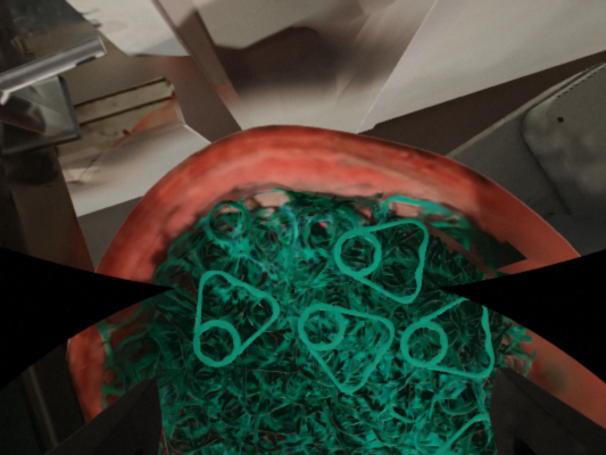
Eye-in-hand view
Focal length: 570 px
> I need to know which of the red container at (220, 164) and point (561, 129) is farther from the camera. Return JSON.
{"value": "point (561, 129)"}
> I need to know which of point (384, 382) and point (580, 75) is farther from the camera. Return JSON.
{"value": "point (580, 75)"}
> I need to know which of point (46, 309) and the green carry ring at (341, 322) is farther from the camera. Return JSON.
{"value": "green carry ring at (341, 322)"}
> Is point (322, 389) more than 600 millimeters from where the picture was taken? Return JSON.
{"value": false}
> what depth is point (321, 334) at
Report lengths in mm. Return JSON.
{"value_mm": 407}
> How far is it from the green carry ring at (341, 322) over to the red container at (220, 164)? Report lengths in mm. Return JSON.
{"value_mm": 136}
> How far is point (434, 438) from where the picture was taken? Report lengths in mm. Return JSON.
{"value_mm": 436}
> Quick check: how far is point (561, 129) from point (322, 389)? Report lengths in mm. Return JSON.
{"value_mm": 707}
